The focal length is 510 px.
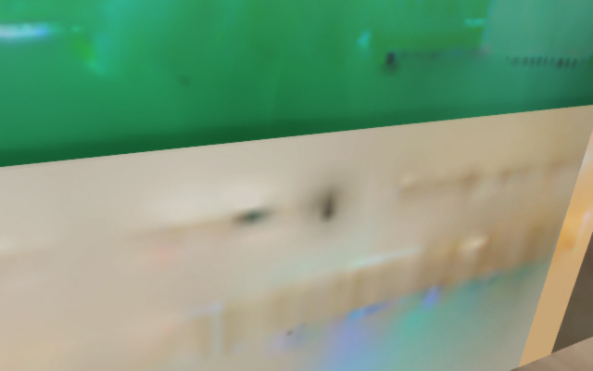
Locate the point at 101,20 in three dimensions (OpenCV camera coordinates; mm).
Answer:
(-192, -162, 498)

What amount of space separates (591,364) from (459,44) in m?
1.57

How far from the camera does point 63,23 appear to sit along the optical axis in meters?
0.48

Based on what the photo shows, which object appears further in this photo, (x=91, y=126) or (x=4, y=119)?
(x=91, y=126)

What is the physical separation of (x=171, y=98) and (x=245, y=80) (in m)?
0.09

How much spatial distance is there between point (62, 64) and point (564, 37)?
0.73 metres

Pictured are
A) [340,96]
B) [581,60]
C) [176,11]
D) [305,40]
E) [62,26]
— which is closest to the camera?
[62,26]

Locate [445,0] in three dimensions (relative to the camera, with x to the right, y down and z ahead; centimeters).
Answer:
(19.9, -24.7, 67.7)

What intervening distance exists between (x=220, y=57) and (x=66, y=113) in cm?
17.3

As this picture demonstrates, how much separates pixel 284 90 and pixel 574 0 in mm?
497

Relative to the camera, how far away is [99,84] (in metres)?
0.52

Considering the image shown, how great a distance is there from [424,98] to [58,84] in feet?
1.56

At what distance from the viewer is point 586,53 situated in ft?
2.75

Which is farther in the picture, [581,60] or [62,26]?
[581,60]

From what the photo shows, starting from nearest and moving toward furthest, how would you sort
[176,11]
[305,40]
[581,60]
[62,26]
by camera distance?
[62,26] → [176,11] → [305,40] → [581,60]

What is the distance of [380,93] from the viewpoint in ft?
2.25

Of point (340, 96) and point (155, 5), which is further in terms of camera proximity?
point (340, 96)

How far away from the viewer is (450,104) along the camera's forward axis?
2.478 ft

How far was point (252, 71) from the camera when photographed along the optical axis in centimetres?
59.4

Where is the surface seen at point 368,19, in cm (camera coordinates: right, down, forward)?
(9.0, -20.8, 63.2)

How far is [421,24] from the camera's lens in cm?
67.3

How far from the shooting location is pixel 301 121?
650 millimetres

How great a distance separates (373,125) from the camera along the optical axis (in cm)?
70.3
